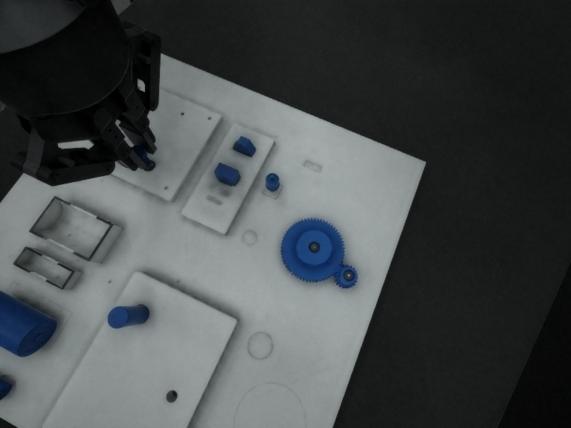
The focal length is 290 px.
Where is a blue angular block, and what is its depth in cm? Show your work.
Location: (233, 177)
Endpoints: (215, 169), (239, 179)
Span in pixels = √((239 − 215)² + (179 − 169)²) = 26 px
Actual span ≈ 2.5 cm
Depth = focal length × actual span ÷ span in pixels = 290 × 2.5 ÷ 26 = 27.9 cm
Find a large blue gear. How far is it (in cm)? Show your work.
Location: (299, 242)
Endpoints: (281, 250), (343, 250)
Span in pixels = 343 − 281 = 62 px
Actual span ≈ 6.0 cm
Depth = focal length × actual span ÷ span in pixels = 290 × 6.0 ÷ 62 = 28.1 cm
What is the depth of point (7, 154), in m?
0.316
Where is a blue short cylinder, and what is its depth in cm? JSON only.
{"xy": [132, 317], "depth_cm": 22.7}
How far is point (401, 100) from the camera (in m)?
0.348
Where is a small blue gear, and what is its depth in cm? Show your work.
Location: (343, 282)
Endpoints: (345, 265), (345, 288)
Span in pixels = 288 − 265 = 23 px
Actual span ≈ 2.1 cm
Depth = focal length × actual span ÷ span in pixels = 290 × 2.1 ÷ 23 = 26.5 cm
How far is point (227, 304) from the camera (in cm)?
27.2
